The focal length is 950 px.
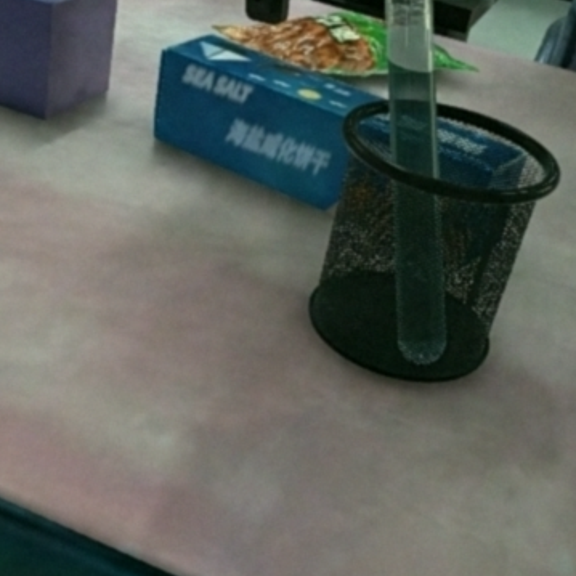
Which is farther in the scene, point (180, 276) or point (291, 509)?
point (180, 276)

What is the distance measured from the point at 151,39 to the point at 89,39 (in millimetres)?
155

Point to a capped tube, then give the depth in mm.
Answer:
(405, 111), 403 mm

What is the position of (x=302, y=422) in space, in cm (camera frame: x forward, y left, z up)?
(37.2, -0.6, -5.3)

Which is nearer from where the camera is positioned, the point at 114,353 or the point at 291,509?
the point at 291,509

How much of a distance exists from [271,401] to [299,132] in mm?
189

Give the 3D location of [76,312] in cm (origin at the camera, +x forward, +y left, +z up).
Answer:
(40.6, 9.1, -1.0)

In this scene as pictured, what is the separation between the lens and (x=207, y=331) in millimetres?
412

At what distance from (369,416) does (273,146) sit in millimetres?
199

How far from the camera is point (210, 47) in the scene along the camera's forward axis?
1.819ft

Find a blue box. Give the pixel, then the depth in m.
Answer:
(279, 113), 0.517 m

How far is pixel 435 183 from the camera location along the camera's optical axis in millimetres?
354

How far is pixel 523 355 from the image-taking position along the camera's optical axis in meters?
0.442

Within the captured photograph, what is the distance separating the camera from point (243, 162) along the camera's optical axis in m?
0.543

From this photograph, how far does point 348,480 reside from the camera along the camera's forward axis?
1.147ft

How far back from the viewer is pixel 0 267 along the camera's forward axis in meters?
0.424

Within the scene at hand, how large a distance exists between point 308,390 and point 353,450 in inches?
1.43

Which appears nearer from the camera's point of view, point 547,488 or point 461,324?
point 547,488

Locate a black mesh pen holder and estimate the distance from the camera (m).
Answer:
(376,342), 0.422 m

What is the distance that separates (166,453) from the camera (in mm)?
343

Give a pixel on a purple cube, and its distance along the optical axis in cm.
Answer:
(42,50), 54.0 cm
